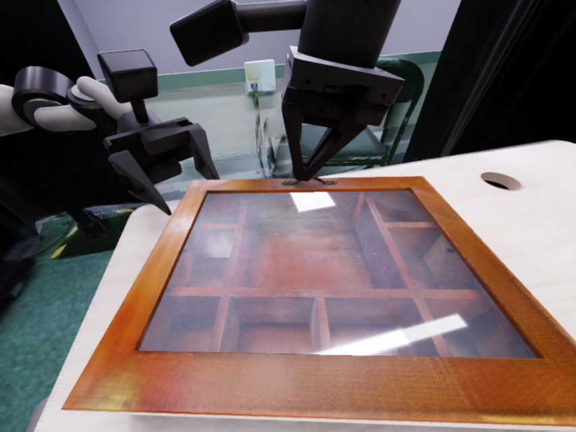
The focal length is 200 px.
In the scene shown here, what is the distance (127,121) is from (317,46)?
0.25 metres

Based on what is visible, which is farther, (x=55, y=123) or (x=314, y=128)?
(x=314, y=128)

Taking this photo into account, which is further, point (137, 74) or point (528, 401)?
point (137, 74)

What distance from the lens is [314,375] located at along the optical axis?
0.10 metres

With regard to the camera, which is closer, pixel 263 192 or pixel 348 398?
pixel 348 398

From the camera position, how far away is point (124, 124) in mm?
242

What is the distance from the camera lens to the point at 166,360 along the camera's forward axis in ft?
0.34

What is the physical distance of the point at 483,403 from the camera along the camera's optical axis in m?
0.10

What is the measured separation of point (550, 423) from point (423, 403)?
1.96 inches

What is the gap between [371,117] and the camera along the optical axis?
13.6cm

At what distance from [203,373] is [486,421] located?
12.8cm

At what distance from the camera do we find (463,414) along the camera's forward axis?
0.312 ft

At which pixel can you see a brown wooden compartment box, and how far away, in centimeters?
(445, 331), 12.3 centimeters

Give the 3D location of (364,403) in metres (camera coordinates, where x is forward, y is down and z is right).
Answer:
(0.096, 0.085, 0.034)

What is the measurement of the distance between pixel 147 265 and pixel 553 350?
244mm

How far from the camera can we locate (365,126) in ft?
0.52

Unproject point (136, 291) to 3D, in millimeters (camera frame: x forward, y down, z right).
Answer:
(130, 50, -103)

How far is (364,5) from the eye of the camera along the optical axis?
11.3 centimetres
